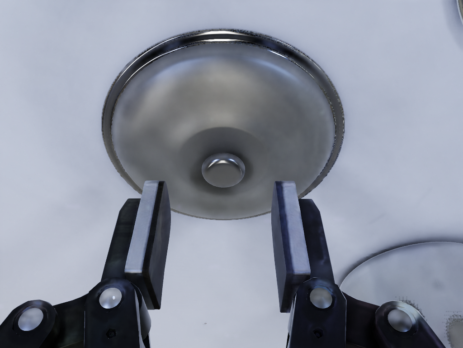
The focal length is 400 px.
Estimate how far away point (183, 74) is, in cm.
13.1
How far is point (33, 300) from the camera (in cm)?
9.8
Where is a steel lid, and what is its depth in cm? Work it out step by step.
Location: (211, 156)
Opposite edges: (100, 123), (345, 123)
Apparent span = 345 - 100 = 245 px
Real span ≈ 9.3 cm
Depth = focal length * real span / apparent span = 400 * 9.3 / 245 = 15.2 cm
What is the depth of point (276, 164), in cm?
15.4
